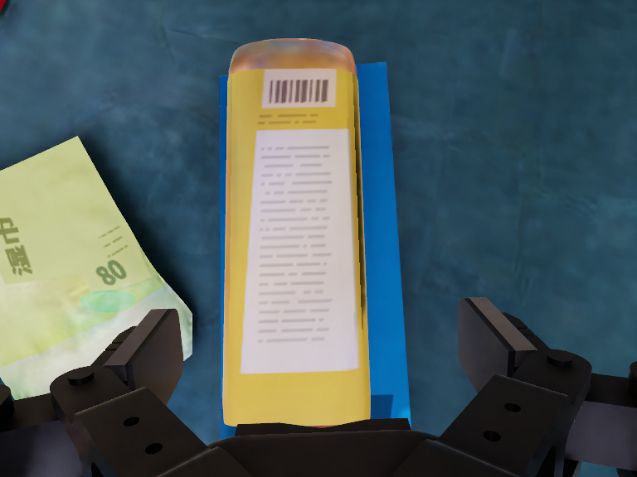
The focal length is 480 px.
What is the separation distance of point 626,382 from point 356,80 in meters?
0.15

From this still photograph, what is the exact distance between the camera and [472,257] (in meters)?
0.29

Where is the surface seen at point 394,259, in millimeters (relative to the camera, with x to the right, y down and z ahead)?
(38, 11, 240)

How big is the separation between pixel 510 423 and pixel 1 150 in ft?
1.10

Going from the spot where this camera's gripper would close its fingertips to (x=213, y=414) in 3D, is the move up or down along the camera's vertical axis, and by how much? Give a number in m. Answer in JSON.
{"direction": "down", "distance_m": 0.073}

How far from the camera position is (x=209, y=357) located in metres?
0.28

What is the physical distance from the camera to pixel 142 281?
0.26 m

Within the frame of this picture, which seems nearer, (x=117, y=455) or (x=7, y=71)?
(x=117, y=455)

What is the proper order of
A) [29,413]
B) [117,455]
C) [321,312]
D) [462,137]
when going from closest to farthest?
[117,455], [29,413], [321,312], [462,137]

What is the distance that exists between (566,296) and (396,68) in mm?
177

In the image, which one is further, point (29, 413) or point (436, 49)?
point (436, 49)

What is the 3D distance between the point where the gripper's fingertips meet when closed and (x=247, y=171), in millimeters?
71

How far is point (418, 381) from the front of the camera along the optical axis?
27.7cm

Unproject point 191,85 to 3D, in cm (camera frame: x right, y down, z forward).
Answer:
(-8.3, -9.9, 31.1)

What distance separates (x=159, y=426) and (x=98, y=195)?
227 millimetres

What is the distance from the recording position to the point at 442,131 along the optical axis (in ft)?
1.00

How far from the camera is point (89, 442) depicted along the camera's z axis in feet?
0.25

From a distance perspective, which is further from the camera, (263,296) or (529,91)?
(529,91)

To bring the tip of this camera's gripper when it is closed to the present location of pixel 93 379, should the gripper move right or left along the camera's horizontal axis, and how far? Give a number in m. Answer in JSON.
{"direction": "left", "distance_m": 0.048}

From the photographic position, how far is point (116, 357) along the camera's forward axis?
0.368 ft

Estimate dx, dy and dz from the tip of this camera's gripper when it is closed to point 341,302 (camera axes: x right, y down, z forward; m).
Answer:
(0.008, -0.003, 0.028)

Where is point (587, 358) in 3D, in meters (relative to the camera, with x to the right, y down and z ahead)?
(0.157, 0.070, 0.279)

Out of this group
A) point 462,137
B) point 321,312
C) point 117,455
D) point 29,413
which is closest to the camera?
point 117,455

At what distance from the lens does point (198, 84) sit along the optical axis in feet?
1.02

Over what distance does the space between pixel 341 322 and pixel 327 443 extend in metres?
0.10

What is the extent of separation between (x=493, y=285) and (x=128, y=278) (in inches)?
8.26

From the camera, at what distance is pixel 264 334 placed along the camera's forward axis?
17.7 centimetres
